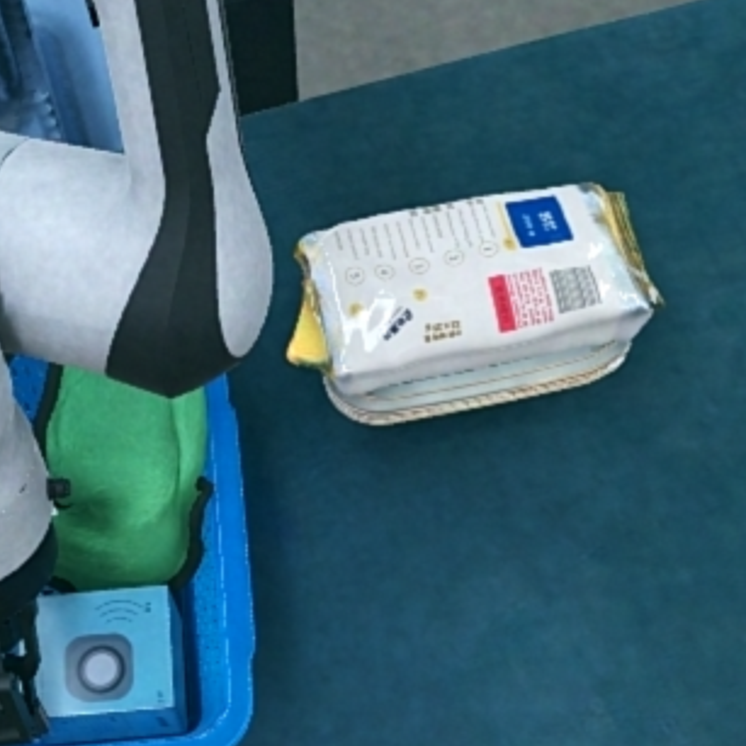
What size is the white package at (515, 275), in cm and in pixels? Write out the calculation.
Actual span: about 21.1 cm
Opposite edges: (299, 318), (638, 251)
Span in pixels = sqrt((638 - 299)^2 + (318 - 251)^2) = 346 px
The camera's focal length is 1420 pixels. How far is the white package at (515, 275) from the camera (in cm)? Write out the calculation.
Depth = focal length * actual span / span in pixels = 1420 * 21.1 / 346 = 86.6 cm
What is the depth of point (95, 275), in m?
0.576
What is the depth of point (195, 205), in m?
0.559
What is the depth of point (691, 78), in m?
1.027
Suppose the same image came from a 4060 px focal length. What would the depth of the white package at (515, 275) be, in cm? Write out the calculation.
Depth = focal length * actual span / span in pixels = 4060 * 21.1 / 346 = 247.6 cm
